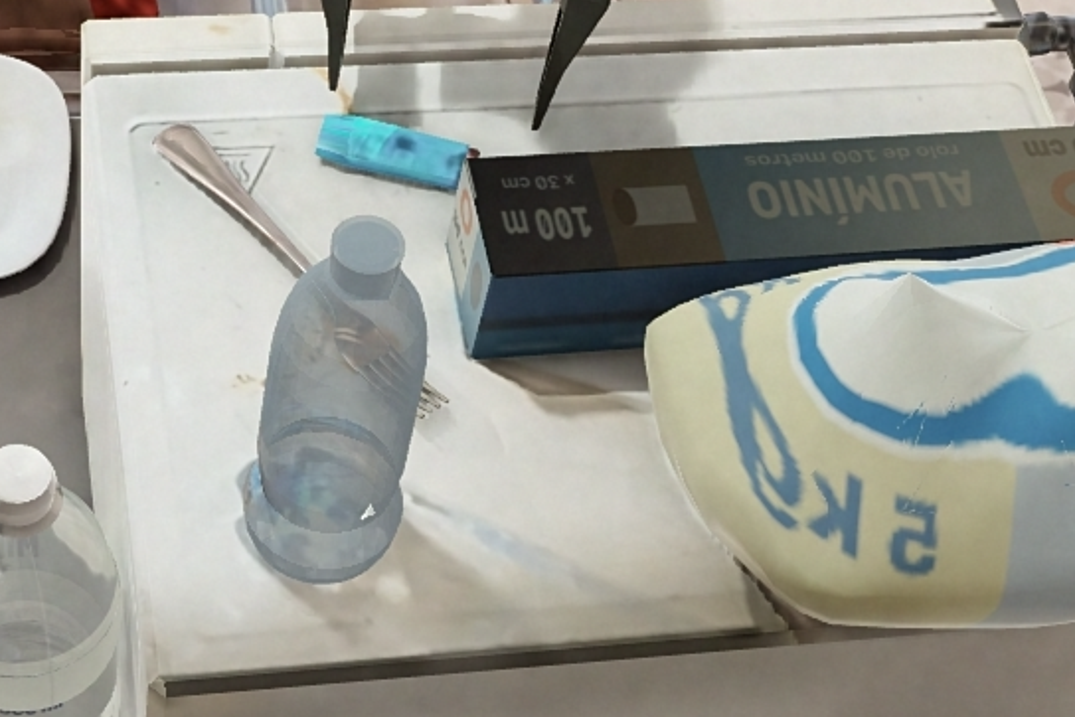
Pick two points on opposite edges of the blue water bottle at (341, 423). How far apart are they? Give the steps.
True size ≈ 6.3 cm
Opposite edges: (260, 410), (412, 436)
Size in pixels = sqrt((412 - 260)^2 + (436 - 410)^2) = 154 px
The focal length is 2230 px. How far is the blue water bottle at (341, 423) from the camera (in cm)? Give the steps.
Distance = focal length * true size / size in pixels = 2230 * 6.3 / 154 = 91.2 cm
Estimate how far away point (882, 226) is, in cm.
104.0
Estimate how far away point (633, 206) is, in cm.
103.1
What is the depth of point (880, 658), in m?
1.017
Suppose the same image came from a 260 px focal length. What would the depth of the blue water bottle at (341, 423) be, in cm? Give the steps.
Distance = focal length * true size / size in pixels = 260 * 6.3 / 154 = 10.6 cm
